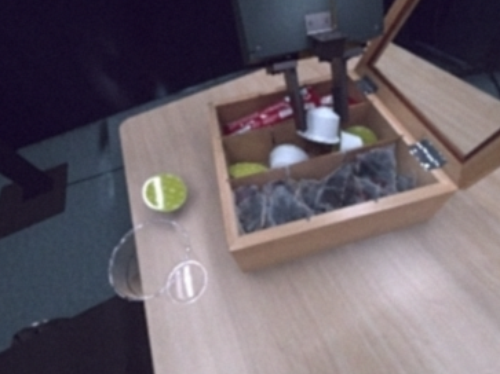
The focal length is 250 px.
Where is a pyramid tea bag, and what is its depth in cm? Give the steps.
Pixel: (349, 186)
Edges: (318, 193), (359, 181)
Apparent size = √((359 − 318)² + (193 − 181)²) = 43 px
True size ≈ 4.5 cm
Depth = focal length × true size ÷ apparent size = 250 × 4.5 ÷ 43 = 26.2 cm
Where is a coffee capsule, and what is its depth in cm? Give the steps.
Pixel: (171, 187)
Edges: (150, 178), (178, 206)
Apparent size = √((178 − 150)² + (206 − 178)²) = 40 px
True size ≈ 5.4 cm
Depth = focal length × true size ÷ apparent size = 250 × 5.4 ÷ 40 = 33.8 cm
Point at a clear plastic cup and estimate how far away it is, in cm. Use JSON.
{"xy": [160, 267], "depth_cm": 27.4}
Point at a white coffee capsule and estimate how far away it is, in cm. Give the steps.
Pixel: (317, 118)
Edges: (317, 108), (317, 141)
Apparent size = 141 − 108 = 33 px
True size ≈ 3.8 cm
Depth = focal length × true size ÷ apparent size = 250 × 3.8 ÷ 33 = 28.8 cm
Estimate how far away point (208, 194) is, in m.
0.356
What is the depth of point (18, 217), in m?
1.191
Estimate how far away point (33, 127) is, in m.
1.447
